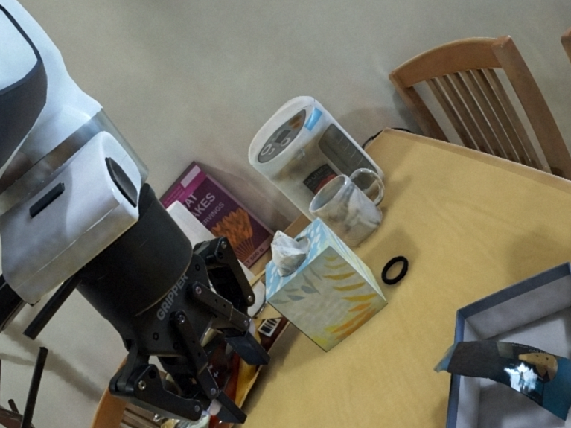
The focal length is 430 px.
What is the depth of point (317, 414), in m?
0.537
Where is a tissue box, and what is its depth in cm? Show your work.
Location: (324, 275)
Edge pixels: (273, 240), (360, 327)
Size in pixels = √((360 - 273)² + (327 - 240)²) = 123 px
Physical size ≈ 17.7 cm
Depth = focal length × physical size / size in pixels = 430 × 17.7 / 123 = 61.9 cm
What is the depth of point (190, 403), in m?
0.264
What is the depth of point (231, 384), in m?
0.696
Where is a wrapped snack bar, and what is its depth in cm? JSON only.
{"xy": [548, 390], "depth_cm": 26.5}
